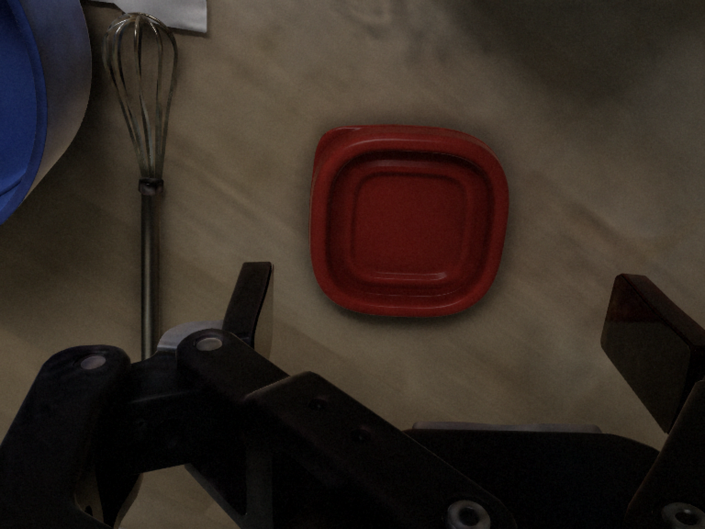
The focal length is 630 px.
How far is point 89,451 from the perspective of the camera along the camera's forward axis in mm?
88

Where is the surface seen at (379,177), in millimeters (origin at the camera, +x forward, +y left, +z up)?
(212, -9, 29)

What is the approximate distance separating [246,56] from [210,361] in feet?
0.415

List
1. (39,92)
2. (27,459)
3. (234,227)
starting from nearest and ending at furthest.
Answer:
(27,459) < (39,92) < (234,227)

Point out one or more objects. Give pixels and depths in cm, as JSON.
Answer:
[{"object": "small metal whisk", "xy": [150, 305], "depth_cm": 23.0}, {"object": "red lid", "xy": [380, 232], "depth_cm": 22.0}]

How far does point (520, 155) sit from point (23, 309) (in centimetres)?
18.9

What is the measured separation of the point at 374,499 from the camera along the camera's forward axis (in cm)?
7.6

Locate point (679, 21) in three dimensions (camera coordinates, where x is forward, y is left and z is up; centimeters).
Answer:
(19.9, -10.3, 7.7)

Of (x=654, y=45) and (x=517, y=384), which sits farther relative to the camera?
(x=517, y=384)

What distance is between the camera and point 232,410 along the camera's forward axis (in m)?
0.098

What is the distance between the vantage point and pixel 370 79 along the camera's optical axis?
205 millimetres

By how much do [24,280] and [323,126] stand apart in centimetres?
12.4

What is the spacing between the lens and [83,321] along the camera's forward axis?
0.238 metres

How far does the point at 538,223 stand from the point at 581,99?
44 millimetres

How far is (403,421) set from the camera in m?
0.260

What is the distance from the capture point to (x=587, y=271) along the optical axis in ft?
0.768

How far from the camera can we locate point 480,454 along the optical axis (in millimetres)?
93

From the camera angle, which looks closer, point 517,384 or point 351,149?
point 351,149
